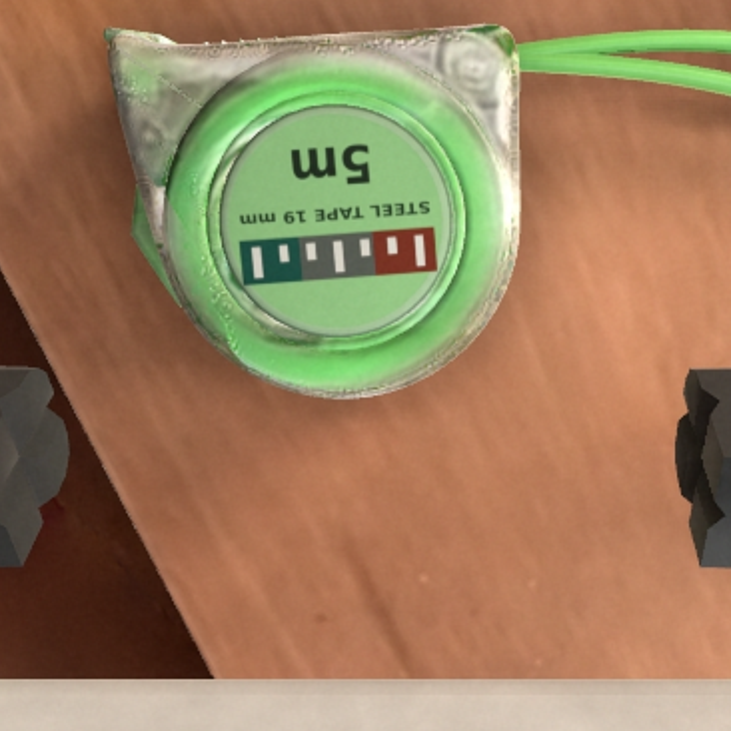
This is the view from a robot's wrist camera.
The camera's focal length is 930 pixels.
1. Which of the tape measure at (358, 228) and the point at (78, 600) is the camera farther from?
[A] the tape measure at (358, 228)
[B] the point at (78, 600)
[B]
2. The point at (270, 62) or the point at (648, 410), which one's closer?
[A] the point at (270, 62)
[B] the point at (648, 410)
[A]
3. Could you estimate how far the point at (48, 224) is from the camera?
[A] 9 cm
[B] 19 cm
[C] 6 cm
[D] 13 cm
[B]
4. From the tape measure at (358, 228), how far is the point at (446, 8)?
[A] 5 cm
[B] 3 cm
[C] 24 cm
[D] 12 cm
[A]
5. Can you tell how far the point at (100, 318) is from the camera?
[A] 5 cm
[B] 10 cm
[C] 20 cm
[D] 37 cm
[C]
6. how far apart the point at (648, 410) and the point at (100, 318)
[A] 11 cm
[B] 78 cm
[C] 41 cm
[D] 22 cm
[A]
7. For this image, is the point at (446, 8) less than 9 cm away from the camera?
[A] No
[B] Yes
[A]
8. distance the point at (48, 224) and the point at (78, 600)
[A] 11 cm
[B] 16 cm
[A]
